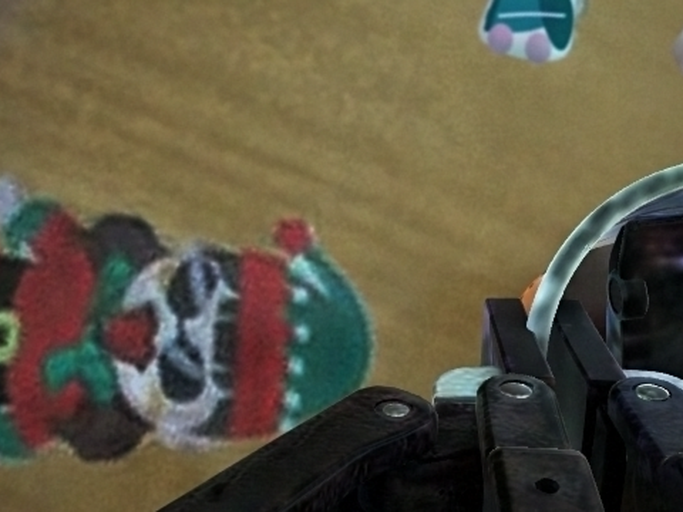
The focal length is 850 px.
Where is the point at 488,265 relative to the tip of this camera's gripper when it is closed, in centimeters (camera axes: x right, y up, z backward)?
(0.9, 1.5, -9.4)

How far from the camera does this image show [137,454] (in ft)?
0.823

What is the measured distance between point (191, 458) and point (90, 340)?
0.046 metres

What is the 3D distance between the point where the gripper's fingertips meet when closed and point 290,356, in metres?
0.102

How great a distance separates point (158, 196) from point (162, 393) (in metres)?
0.059

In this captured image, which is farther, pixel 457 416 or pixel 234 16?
pixel 234 16

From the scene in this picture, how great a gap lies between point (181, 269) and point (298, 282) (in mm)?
35

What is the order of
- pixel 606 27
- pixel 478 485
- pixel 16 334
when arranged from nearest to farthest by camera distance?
pixel 478 485 → pixel 16 334 → pixel 606 27

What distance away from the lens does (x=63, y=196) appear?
258mm

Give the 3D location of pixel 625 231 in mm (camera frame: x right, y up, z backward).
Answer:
(56, 5, -167)

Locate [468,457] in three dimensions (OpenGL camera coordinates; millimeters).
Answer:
(18, -28, -118)

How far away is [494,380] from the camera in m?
0.126

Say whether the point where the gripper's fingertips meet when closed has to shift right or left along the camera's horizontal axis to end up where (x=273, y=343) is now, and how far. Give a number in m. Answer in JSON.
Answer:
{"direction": "left", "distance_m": 0.057}

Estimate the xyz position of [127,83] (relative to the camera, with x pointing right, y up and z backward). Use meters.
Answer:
(-0.066, 0.053, -0.263)

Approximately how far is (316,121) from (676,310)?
132mm

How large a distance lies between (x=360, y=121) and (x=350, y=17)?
0.034 m

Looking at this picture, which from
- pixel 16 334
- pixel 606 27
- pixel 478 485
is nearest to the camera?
pixel 478 485

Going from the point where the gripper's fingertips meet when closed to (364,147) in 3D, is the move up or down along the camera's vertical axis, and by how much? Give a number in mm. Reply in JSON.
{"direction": "up", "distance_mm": 52}

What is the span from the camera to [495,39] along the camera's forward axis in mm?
271

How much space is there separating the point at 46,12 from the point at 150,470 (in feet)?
0.468

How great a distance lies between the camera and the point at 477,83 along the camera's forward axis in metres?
0.269

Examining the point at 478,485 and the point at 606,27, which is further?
the point at 606,27

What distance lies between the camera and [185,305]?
0.257 meters

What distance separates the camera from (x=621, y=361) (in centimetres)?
17.6

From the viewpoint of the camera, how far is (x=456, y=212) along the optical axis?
26.4 cm

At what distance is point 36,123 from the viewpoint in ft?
0.854
